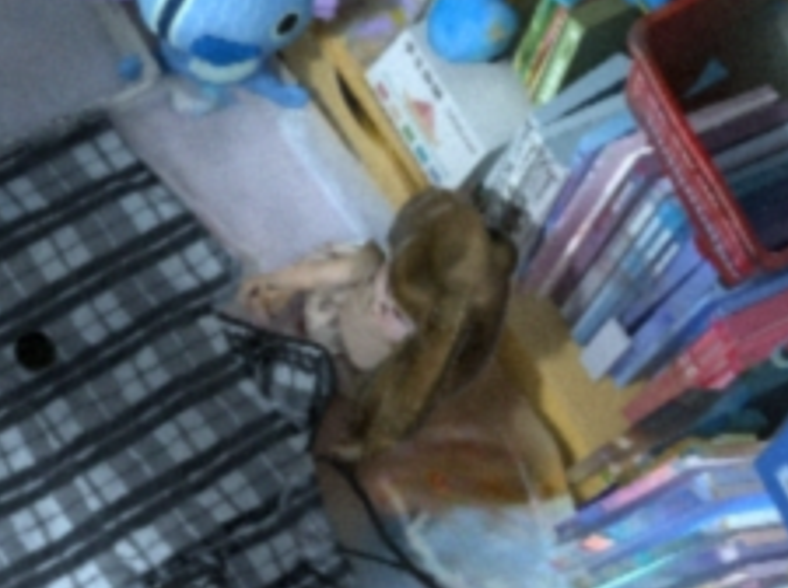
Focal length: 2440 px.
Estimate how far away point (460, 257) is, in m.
1.811
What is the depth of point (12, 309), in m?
1.918
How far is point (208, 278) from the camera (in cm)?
196.2
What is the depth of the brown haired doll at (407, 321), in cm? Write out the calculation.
Actual span: about 14.1 cm
Edge pixels: (361, 245), (453, 398)
Span in pixels = sqrt((453 - 361)^2 + (398 - 245)^2) = 179 px
Distance = focal length * actual span / span in pixels = 2440 * 14.1 / 179 = 192.2 cm
